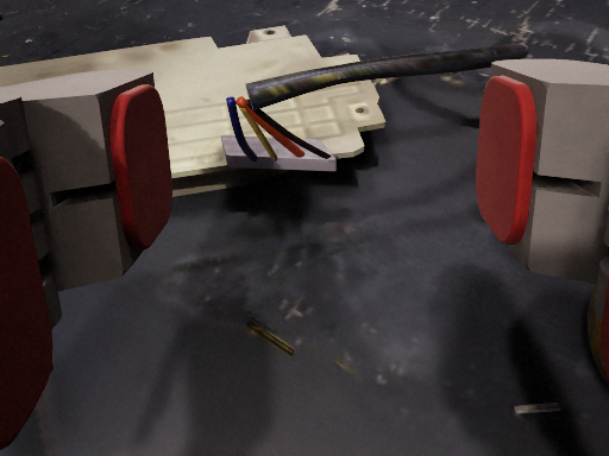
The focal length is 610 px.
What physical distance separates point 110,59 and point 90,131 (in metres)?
0.167

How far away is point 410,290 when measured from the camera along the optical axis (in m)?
0.185

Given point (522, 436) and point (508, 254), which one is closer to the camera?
point (522, 436)

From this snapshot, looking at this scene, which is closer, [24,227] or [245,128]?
[24,227]

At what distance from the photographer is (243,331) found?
0.178 m

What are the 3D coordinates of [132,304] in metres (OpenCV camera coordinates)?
(-0.053, 0.024, 0.188)

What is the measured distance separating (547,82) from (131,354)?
132mm

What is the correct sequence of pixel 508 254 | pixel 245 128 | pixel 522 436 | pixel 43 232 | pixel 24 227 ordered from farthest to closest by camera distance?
1. pixel 245 128
2. pixel 508 254
3. pixel 522 436
4. pixel 43 232
5. pixel 24 227

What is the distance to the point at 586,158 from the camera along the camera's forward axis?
0.100 m

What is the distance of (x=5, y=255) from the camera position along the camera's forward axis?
0.223 feet

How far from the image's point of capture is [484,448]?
150mm

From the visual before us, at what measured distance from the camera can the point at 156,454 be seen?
0.153m

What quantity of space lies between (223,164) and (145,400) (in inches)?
3.13

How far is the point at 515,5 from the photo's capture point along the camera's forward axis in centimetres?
31.1

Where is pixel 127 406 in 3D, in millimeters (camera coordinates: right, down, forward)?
(-47, 48, 163)

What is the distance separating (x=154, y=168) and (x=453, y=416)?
0.097m

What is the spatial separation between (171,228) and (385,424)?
100mm

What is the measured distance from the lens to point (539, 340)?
0.170 metres

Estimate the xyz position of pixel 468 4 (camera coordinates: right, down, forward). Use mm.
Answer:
(85, -116, 315)

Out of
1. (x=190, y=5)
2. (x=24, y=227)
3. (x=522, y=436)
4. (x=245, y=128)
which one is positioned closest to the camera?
(x=24, y=227)

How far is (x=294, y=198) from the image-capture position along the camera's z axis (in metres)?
0.218

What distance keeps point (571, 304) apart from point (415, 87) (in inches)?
4.85

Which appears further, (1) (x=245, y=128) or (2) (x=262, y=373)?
(1) (x=245, y=128)
